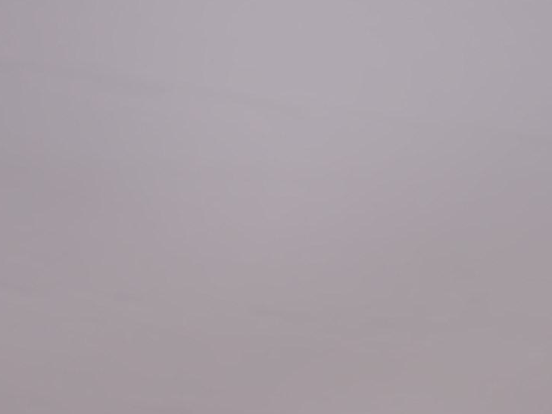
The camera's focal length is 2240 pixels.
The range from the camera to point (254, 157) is 66.9 cm.
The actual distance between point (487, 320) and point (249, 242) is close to 9.1 cm.
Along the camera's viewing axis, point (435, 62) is 65.1 cm out.
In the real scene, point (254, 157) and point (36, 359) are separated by 10.8 cm, point to point.
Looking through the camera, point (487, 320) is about 73.6 cm away.
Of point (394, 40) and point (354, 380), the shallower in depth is point (394, 40).
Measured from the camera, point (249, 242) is 69.5 cm away.
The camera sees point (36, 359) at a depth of 72.1 cm.
